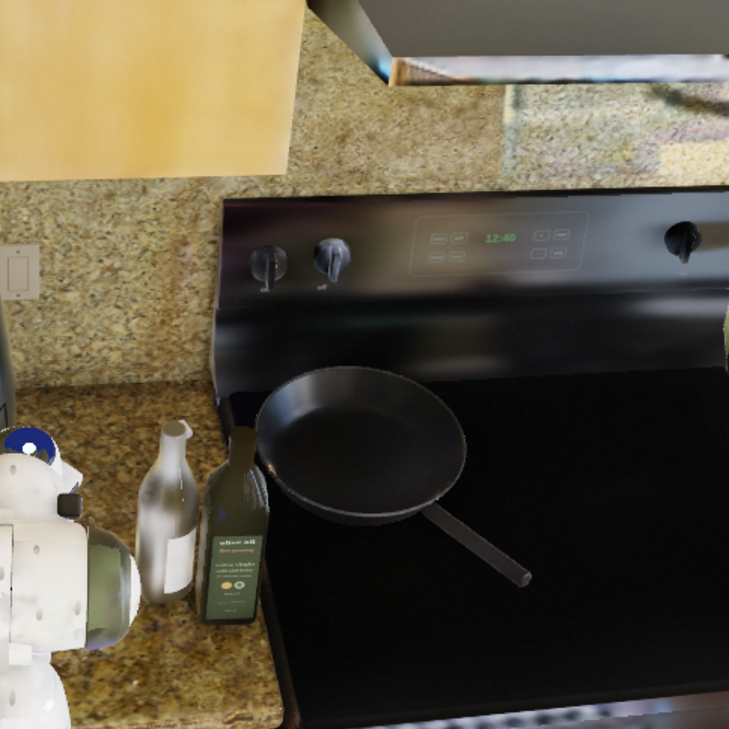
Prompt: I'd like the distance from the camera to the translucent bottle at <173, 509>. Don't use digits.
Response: eight feet

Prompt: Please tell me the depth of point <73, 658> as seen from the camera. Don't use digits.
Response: eight feet

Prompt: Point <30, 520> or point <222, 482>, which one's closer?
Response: point <30, 520>

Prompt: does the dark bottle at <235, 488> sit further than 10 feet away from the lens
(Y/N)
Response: N

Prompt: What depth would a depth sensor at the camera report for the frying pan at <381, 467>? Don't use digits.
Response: nine feet

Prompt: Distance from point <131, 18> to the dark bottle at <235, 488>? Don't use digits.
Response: two feet

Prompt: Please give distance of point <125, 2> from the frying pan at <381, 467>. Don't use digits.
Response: three feet

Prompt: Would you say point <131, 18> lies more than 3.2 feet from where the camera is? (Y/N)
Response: Y

